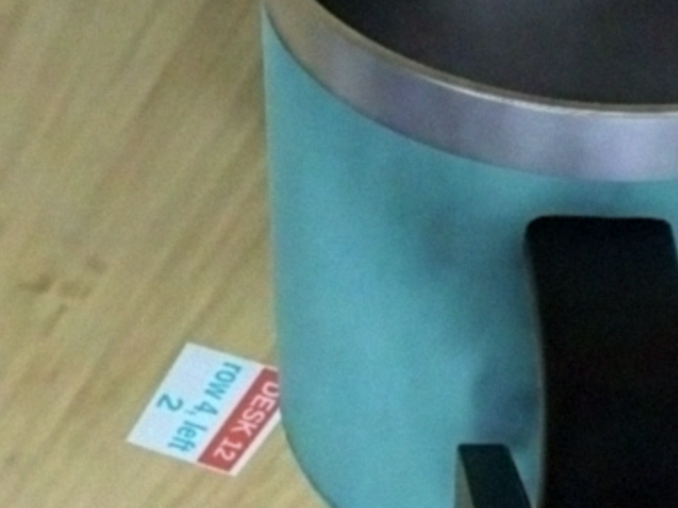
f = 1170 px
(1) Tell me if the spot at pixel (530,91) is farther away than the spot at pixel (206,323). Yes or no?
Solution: no
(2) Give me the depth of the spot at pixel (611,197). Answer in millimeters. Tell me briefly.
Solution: I'd estimate 140 mm.
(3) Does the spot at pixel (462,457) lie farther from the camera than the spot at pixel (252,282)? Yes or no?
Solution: no
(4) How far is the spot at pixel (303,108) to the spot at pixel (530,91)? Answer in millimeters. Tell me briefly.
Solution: ~90 mm
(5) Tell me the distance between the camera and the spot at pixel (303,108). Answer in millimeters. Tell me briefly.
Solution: 158 mm or so.
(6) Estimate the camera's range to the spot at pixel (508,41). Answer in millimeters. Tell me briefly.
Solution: 228 mm from the camera.
